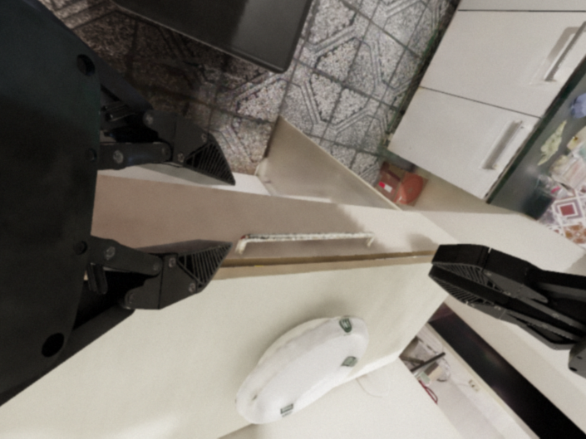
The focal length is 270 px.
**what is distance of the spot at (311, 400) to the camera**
17.0 in

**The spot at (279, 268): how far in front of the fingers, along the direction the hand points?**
4.5 in

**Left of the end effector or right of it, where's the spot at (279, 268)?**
right

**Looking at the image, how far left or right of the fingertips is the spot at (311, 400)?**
1.4 in to the right

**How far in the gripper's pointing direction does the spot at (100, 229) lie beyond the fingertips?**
1.3 in

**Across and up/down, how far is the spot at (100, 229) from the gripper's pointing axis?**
4.9 in to the left / 0.5 in down

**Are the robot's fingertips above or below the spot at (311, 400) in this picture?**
above

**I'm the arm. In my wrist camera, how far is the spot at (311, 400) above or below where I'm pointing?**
11.3 in down

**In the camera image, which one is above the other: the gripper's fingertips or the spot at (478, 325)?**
the gripper's fingertips

